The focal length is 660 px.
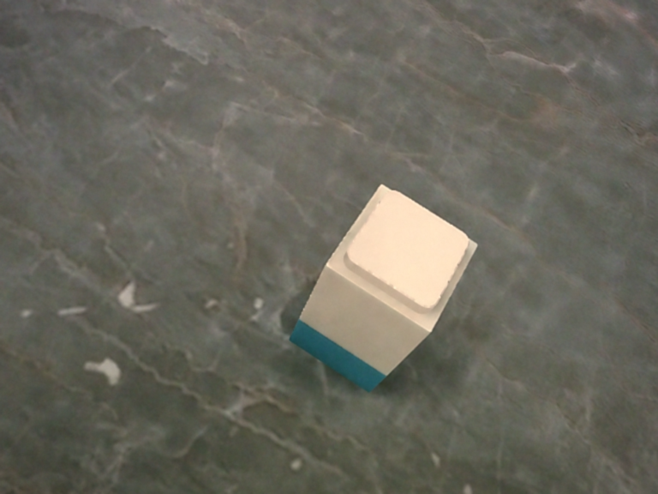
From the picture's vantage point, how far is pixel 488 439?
21.8 cm

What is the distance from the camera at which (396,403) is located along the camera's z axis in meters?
0.217

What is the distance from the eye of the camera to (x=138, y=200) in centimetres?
23.0

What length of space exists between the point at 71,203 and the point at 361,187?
0.343ft

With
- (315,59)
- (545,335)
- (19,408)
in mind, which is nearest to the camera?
(19,408)

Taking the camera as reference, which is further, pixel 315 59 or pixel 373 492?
pixel 315 59

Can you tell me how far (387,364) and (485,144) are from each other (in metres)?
0.125

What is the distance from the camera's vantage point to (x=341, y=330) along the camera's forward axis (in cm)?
19.2

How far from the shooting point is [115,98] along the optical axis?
0.248 metres

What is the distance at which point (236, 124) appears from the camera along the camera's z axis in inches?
10.02

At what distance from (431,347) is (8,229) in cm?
14.6

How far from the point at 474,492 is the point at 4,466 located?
0.140m

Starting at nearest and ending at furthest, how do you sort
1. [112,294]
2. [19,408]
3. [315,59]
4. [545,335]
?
[19,408] → [112,294] → [545,335] → [315,59]

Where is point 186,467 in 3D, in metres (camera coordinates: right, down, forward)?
(-0.042, 0.065, 0.194)

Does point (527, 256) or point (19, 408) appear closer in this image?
point (19, 408)

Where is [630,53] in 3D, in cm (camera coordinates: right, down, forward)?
(14.9, -9.6, 32.7)

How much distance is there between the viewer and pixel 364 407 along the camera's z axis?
0.702 ft

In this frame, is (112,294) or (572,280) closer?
(112,294)

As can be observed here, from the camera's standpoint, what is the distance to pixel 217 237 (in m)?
0.230

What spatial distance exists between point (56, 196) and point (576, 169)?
0.208m

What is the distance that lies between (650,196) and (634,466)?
119 millimetres

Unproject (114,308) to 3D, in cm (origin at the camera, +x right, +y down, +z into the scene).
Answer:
(-6.9, 2.0, 21.1)

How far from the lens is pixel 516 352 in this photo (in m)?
0.236
